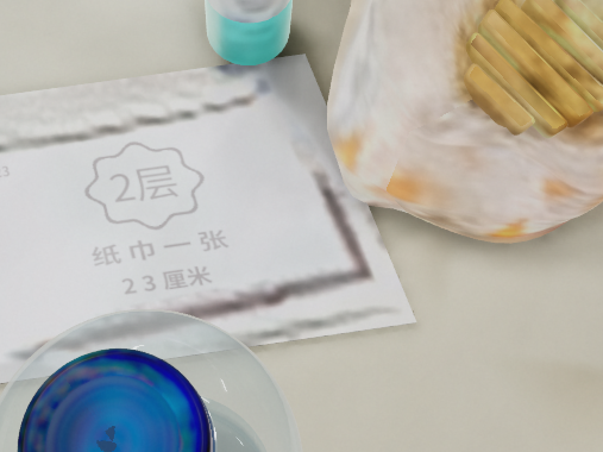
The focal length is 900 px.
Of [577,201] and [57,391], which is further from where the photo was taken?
[577,201]

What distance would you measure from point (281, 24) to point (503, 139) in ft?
0.34

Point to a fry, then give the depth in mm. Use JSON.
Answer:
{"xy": [559, 22], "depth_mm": 365}

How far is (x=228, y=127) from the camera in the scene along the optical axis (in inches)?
15.03

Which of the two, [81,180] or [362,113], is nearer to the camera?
[362,113]

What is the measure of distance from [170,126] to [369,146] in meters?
0.09

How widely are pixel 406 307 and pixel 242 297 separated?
0.07 m

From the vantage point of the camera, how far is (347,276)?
36.3 centimetres

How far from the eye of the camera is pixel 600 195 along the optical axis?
353mm

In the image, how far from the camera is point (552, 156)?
35.7 cm

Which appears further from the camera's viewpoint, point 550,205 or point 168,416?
point 550,205

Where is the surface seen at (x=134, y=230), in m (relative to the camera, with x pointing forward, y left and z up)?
(0.363, 0.068, -0.002)

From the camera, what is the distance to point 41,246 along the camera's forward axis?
359 millimetres

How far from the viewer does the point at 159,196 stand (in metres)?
0.37

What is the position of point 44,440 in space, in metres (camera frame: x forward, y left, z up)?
(0.144, 0.042, -0.035)

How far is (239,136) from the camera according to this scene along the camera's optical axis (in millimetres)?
381

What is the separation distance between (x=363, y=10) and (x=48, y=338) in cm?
17.4

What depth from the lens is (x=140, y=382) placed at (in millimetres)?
148
